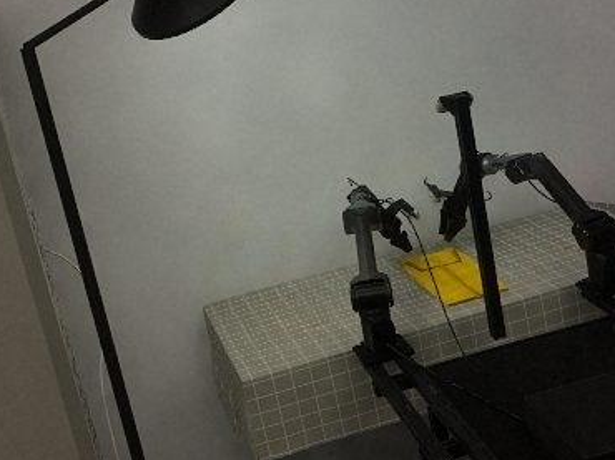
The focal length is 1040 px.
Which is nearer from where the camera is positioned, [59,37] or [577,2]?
[59,37]

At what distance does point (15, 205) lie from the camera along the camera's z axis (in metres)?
2.46

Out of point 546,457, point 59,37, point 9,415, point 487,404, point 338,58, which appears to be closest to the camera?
point 546,457

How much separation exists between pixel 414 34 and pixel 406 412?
1245 mm

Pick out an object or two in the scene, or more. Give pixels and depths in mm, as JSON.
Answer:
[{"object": "box", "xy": [594, 449], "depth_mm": 1842}]

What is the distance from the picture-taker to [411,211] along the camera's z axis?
9.580ft

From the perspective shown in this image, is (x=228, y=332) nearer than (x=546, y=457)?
No

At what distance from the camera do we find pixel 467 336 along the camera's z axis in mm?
2629

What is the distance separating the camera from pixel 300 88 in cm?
294.9

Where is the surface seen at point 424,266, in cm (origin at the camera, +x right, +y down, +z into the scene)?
(33.0, 10.3, 295.9)

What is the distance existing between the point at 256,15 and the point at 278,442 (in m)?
1.16

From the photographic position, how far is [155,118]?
2.87 metres

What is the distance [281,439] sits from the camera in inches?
100.67

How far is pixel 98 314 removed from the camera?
2010mm

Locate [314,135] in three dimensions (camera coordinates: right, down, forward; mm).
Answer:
(21, -273, 2994)

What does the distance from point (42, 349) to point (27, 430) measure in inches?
8.49

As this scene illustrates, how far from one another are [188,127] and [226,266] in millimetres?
426

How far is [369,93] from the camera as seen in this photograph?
3005 millimetres
